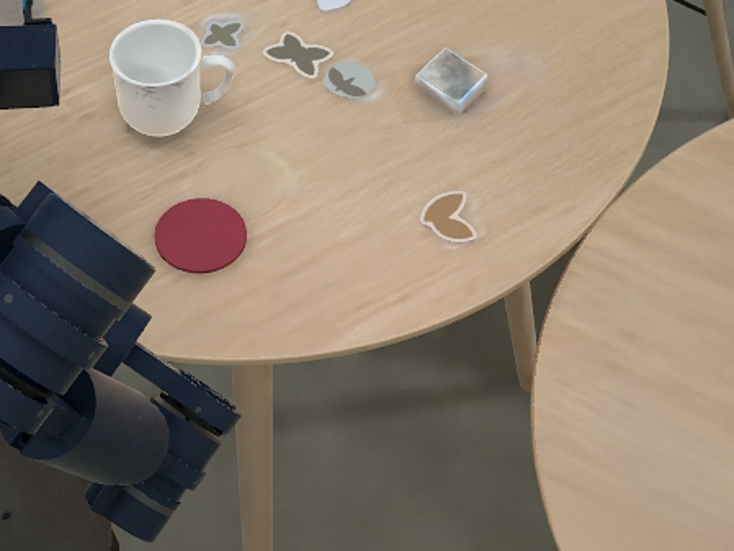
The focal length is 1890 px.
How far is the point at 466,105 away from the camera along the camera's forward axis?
2.022 meters

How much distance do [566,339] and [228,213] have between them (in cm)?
36.7

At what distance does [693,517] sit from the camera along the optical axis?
1.740 m

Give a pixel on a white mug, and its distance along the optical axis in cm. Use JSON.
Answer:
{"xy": [154, 58], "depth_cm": 198.6}

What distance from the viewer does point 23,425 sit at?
132.0 centimetres

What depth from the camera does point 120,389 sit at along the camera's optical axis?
1.475 metres

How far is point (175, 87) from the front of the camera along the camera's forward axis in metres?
1.908

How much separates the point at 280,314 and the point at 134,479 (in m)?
0.359

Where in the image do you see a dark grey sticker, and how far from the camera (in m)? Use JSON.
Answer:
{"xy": [306, 61], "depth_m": 2.056}

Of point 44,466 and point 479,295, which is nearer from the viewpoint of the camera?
point 479,295

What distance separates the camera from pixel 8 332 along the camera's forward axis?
130.0 centimetres

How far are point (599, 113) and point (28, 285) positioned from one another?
887 mm

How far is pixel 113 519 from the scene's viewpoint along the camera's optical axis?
1592 millimetres

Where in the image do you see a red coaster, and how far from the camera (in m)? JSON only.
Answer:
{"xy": [180, 242], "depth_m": 1.903}

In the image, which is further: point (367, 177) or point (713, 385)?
point (367, 177)

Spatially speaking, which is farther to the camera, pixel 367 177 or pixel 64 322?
pixel 367 177

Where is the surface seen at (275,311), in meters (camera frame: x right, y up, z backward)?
(-0.090, -0.035, -1.863)

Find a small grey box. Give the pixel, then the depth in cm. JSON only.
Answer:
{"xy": [450, 87], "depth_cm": 201.8}

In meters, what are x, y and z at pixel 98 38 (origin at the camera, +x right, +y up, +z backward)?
(-0.293, 0.259, -2.070)

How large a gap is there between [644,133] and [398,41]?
29.0 centimetres

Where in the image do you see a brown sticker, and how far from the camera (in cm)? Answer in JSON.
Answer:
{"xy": [450, 226], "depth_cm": 192.9}

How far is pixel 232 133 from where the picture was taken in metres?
1.996
